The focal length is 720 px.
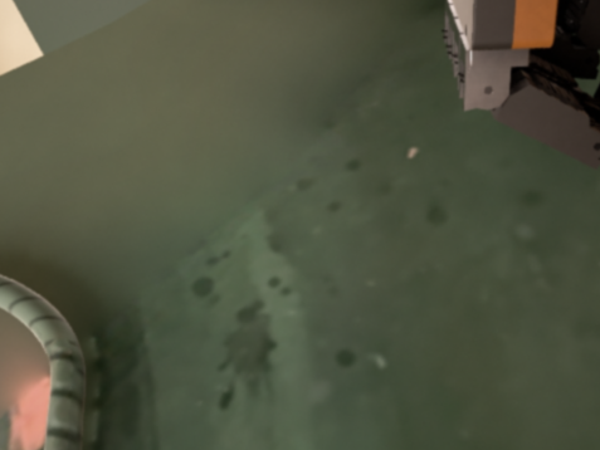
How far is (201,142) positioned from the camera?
47.1 cm

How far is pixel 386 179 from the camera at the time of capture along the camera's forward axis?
1.385 feet

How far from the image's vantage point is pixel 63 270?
1.389ft

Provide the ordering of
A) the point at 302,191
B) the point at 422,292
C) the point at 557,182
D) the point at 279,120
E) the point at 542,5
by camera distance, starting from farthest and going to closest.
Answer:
the point at 279,120
the point at 302,191
the point at 557,182
the point at 422,292
the point at 542,5

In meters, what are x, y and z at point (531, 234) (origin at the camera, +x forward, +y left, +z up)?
(0.380, -0.121, -0.005)

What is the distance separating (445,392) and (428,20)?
282 mm

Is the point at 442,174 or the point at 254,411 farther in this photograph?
the point at 442,174

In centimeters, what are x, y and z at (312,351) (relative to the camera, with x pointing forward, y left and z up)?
(36.0, -0.6, -6.3)

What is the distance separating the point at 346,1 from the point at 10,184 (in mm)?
275

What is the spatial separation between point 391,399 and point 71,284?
19.7 centimetres

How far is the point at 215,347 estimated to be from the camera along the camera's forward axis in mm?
372

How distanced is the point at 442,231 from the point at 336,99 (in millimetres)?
130

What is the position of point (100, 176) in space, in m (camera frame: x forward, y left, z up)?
(0.469, 0.130, 0.032)

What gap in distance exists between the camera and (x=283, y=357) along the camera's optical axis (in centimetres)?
36.1

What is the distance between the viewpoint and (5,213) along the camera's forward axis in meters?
0.46

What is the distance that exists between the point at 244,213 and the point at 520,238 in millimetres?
155

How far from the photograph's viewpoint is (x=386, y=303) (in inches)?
14.55

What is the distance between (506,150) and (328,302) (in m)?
0.14

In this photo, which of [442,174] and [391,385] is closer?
[391,385]

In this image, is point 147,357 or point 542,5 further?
point 147,357

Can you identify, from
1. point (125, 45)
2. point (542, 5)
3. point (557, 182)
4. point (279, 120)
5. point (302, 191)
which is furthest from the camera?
point (125, 45)

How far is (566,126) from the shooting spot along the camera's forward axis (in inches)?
12.80

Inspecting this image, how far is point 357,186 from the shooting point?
0.42m
